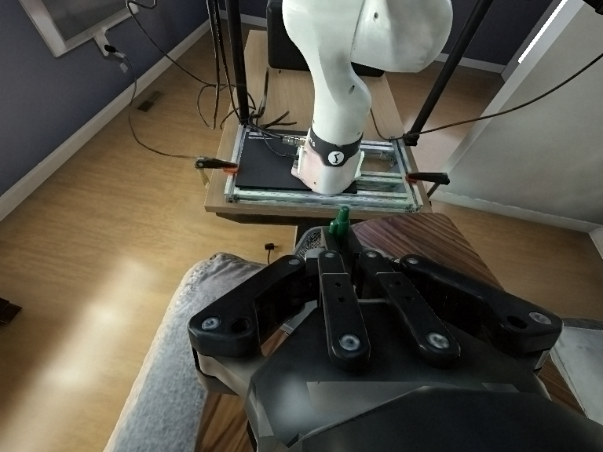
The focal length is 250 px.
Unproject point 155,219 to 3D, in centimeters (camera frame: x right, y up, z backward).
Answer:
(-84.2, 3.8, -145.0)

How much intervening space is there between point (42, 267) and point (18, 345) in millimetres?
363

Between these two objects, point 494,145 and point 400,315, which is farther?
point 494,145

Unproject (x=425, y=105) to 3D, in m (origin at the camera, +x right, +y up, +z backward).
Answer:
(0.359, 0.348, -0.728)

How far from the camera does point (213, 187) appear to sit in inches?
26.35

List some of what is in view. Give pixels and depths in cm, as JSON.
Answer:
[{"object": "pen", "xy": [341, 228], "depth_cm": 15.2}]

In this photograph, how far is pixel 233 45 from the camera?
621mm

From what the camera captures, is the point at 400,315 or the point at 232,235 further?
the point at 232,235

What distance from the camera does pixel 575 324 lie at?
2.939 feet

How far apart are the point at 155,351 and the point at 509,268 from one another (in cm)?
183.1

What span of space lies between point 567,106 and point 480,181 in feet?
1.673

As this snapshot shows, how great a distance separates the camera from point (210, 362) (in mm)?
82

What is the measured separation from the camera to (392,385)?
0.066 m

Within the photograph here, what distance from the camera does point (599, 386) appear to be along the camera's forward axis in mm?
479

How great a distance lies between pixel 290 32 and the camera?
400 mm

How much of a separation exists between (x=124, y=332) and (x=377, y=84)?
1.518 metres

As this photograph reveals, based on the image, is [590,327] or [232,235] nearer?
[590,327]

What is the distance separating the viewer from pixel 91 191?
1.516 meters
